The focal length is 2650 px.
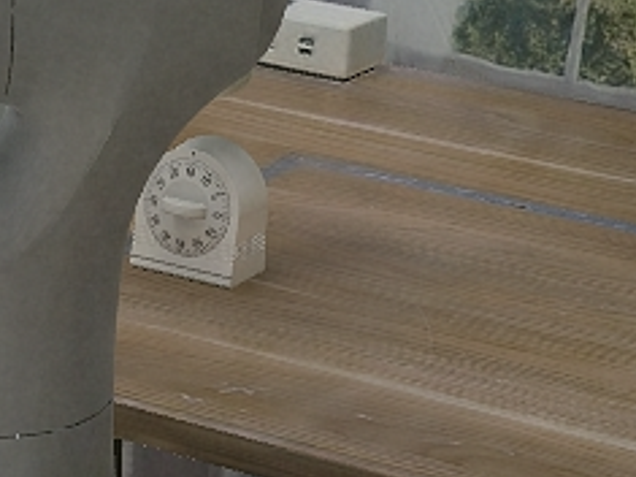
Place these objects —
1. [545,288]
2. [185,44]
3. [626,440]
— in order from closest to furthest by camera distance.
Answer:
[185,44]
[626,440]
[545,288]

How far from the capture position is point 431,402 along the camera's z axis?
5.171 feet

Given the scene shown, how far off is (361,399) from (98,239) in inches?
17.91

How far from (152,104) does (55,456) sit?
0.543 ft

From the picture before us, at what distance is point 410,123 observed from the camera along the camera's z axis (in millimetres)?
2099

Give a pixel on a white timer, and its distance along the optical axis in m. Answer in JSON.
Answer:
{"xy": [196, 188], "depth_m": 1.731}

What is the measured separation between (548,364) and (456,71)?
2.125ft

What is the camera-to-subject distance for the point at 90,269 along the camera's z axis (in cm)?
115.1

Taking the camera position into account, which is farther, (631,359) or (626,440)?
(631,359)

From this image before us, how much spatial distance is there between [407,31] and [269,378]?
72.5 centimetres

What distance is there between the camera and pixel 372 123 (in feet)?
6.87

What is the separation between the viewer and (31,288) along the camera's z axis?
113.5cm

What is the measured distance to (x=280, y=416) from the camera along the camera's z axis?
1547mm

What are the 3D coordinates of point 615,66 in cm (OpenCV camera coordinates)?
(24.4, -14.1, 217.2)

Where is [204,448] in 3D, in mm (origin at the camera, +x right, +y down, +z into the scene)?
(-66, 122, 1536)

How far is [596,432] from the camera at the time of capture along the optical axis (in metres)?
1.55

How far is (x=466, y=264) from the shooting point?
1.80m
